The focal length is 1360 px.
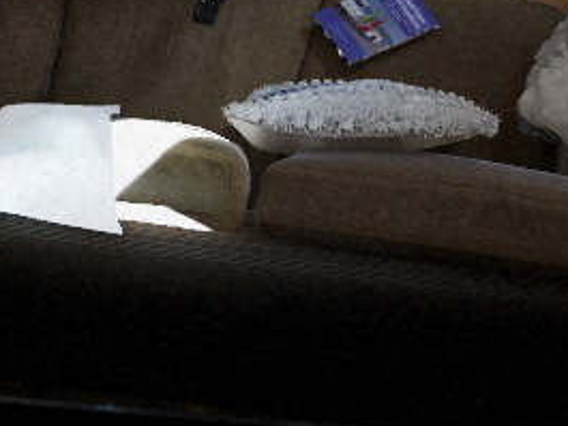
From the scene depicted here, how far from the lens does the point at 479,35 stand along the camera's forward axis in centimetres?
297.6

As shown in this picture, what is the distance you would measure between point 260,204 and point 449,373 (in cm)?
56.5

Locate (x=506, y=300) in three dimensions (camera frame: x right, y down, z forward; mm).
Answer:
(387, 152, 2345)

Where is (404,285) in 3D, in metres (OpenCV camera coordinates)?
(0.209, 0.126, 2.362)

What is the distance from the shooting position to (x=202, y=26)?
299.5 cm

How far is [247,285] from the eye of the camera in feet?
8.010

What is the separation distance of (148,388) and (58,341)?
0.804 feet

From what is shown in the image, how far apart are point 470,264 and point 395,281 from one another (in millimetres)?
134

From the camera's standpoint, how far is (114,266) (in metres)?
2.459

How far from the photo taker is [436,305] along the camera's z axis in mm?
2391

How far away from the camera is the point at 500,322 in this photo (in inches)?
94.79

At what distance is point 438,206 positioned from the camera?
230.6cm

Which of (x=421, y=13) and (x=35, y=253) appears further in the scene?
(x=421, y=13)

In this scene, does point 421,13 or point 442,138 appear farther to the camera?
point 421,13

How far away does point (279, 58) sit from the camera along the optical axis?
297.3 centimetres

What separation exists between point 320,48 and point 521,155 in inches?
19.50

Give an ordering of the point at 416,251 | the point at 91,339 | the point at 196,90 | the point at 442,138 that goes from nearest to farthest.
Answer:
the point at 416,251 → the point at 442,138 → the point at 91,339 → the point at 196,90
